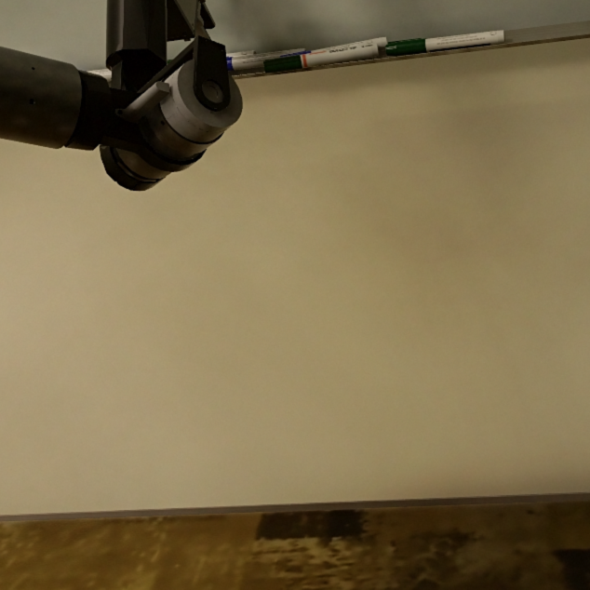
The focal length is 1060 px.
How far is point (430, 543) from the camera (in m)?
1.725
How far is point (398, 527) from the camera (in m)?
1.768
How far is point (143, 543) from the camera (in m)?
1.835
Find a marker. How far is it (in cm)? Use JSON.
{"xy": [464, 42], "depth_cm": 127.5}
